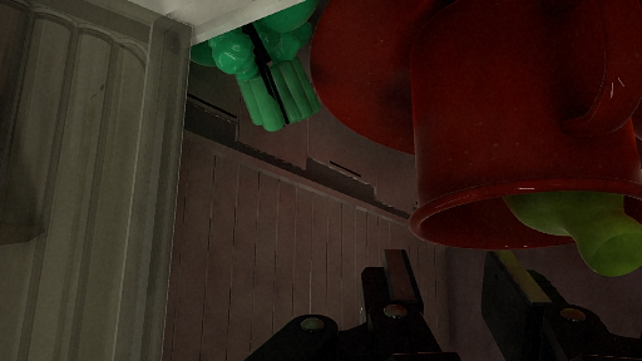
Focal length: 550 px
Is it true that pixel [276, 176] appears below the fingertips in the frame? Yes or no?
No.

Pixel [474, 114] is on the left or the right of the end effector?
Looks like right.

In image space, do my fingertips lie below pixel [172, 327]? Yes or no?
No.

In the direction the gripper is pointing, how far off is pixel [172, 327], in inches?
0.6 inches from the fingertips.

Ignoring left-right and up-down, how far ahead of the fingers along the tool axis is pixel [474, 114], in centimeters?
3.2 centimeters from the fingertips.

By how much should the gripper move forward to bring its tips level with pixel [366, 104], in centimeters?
Around 11.0 centimeters forward.

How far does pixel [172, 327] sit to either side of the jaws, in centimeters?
Maybe 8.9 centimeters left.

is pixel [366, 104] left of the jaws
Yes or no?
Yes.

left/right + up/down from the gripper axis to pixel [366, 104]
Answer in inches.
The gripper should go 0.7 inches left and 1.6 inches up.

